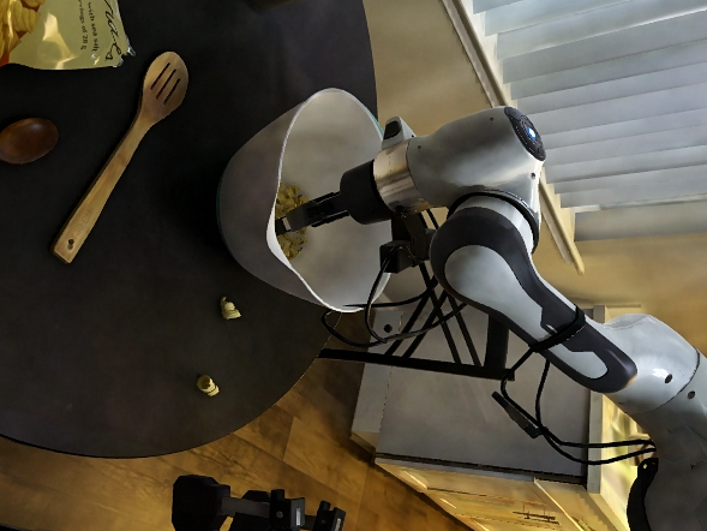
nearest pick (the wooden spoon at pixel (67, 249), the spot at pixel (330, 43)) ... wooden spoon at pixel (67, 249)
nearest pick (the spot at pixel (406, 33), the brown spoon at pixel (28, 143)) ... brown spoon at pixel (28, 143)
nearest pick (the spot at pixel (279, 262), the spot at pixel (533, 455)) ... spot at pixel (279, 262)
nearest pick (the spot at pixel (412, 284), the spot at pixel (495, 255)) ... spot at pixel (495, 255)
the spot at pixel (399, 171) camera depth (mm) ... 765
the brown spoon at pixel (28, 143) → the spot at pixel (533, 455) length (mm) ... 2027
